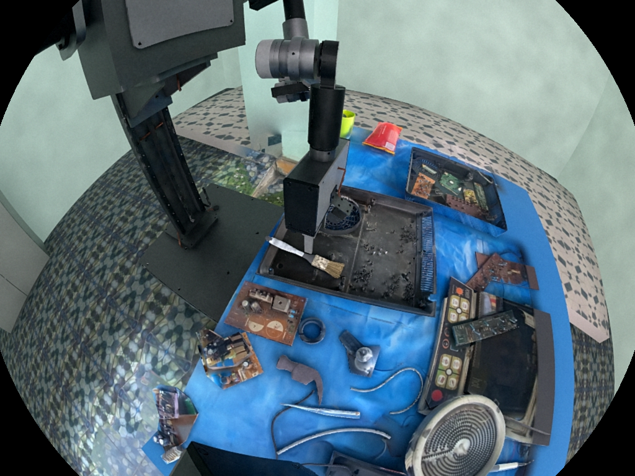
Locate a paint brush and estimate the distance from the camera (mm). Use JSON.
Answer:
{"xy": [332, 268], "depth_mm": 460}

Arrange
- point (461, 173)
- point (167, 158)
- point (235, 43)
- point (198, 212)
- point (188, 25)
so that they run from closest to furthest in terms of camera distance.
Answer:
point (188, 25), point (235, 43), point (167, 158), point (461, 173), point (198, 212)

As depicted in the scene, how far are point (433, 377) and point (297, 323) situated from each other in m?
0.279

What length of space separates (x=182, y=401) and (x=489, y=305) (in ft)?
2.159

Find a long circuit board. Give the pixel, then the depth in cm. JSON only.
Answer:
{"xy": [491, 324], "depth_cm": 37.6}

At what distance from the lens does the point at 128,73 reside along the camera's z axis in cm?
19.2

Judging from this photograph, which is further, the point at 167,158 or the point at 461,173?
the point at 461,173

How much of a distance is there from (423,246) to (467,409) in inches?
14.44

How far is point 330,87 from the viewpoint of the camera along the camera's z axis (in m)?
0.220

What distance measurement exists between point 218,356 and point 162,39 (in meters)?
0.530

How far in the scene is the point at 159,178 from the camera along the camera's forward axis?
1.977ft

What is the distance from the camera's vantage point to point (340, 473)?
22.7 centimetres

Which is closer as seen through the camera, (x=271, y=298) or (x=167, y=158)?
(x=271, y=298)

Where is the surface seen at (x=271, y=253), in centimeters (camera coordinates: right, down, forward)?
(-9.7, 3.2, 47.9)

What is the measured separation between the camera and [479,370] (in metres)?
0.323

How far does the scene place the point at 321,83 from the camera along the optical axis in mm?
219

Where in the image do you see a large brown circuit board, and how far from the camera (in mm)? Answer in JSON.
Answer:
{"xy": [253, 298], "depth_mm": 438}

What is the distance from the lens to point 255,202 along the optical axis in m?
0.934

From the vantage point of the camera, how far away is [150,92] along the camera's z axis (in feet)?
0.962

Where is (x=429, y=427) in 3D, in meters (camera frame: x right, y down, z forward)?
(0.175, 0.296, 0.247)

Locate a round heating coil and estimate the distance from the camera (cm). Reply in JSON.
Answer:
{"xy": [454, 447], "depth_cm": 22.4}
